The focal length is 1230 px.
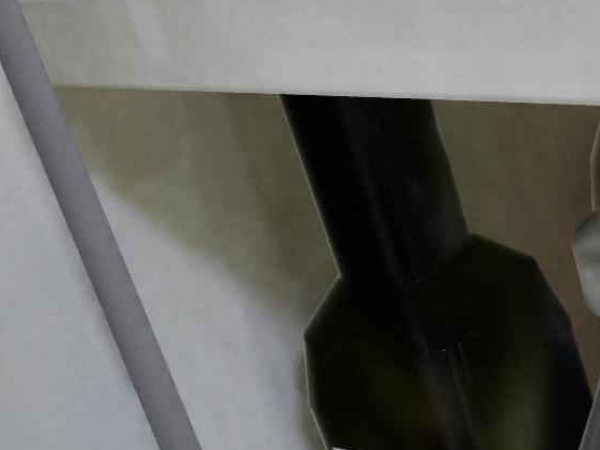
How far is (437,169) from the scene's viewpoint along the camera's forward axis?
0.284 m

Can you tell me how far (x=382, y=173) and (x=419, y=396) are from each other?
0.052 meters

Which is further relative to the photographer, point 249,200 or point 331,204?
point 249,200

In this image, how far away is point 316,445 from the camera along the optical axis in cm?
35.8

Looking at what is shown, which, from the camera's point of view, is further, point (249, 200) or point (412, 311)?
point (249, 200)

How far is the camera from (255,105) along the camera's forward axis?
33.3cm

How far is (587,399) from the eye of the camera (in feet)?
1.017

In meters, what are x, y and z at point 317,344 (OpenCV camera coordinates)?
(0.004, 0.029, 0.298)

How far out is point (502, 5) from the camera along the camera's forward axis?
5.75 inches

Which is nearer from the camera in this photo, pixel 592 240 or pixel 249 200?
pixel 592 240

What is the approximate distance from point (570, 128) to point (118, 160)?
0.174 m

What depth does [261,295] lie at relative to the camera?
1.117 feet

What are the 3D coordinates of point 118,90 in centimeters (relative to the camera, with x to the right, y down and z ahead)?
(-4.5, -3.3, 30.8)

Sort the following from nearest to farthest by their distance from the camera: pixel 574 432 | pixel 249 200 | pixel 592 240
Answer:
1. pixel 592 240
2. pixel 574 432
3. pixel 249 200

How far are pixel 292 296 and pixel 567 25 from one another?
21.5 cm

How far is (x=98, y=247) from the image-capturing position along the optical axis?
253mm

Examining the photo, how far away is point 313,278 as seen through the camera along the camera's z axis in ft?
1.152

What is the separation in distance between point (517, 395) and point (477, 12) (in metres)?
0.155

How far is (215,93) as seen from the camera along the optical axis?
1.067 ft

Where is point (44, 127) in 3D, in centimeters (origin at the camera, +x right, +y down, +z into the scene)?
(-5.0, -1.9, 24.3)

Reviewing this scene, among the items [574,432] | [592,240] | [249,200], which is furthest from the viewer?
[249,200]

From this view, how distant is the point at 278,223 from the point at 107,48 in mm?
123
